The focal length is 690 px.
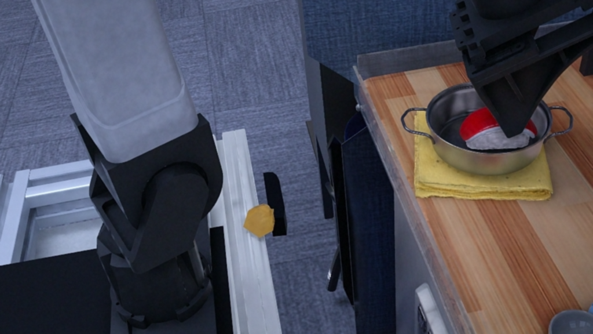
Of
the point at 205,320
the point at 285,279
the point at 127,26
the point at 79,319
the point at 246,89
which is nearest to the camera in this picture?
the point at 127,26

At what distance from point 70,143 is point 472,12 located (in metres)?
1.238

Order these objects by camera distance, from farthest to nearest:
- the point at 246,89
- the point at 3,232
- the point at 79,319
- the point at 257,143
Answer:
the point at 246,89
the point at 257,143
the point at 3,232
the point at 79,319

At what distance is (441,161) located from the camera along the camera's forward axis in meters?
0.567

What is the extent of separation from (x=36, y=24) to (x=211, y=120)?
2.655 feet

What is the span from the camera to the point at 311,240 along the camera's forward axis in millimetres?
1252

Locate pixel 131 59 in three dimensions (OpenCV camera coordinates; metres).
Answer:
(-0.084, -0.055, 0.350)

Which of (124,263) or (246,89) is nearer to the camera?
(124,263)

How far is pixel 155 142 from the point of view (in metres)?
0.373

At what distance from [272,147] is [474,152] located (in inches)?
38.05

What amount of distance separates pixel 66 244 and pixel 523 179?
0.392 meters

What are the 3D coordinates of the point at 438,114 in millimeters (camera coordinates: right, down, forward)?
(123, -45, 593)

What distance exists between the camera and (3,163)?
60.14 inches

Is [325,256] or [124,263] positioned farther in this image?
[325,256]

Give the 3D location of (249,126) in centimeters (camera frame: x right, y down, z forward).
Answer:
(-10.5, -9.2, 154.0)

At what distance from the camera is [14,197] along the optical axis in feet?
1.967

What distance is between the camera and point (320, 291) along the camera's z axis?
1.160 m

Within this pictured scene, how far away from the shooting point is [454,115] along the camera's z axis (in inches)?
23.86

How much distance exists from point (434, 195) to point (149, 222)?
0.811ft

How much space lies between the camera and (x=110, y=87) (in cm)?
35.0

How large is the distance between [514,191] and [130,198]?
304mm

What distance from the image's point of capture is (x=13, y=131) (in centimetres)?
162.1

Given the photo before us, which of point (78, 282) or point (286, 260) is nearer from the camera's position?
point (78, 282)
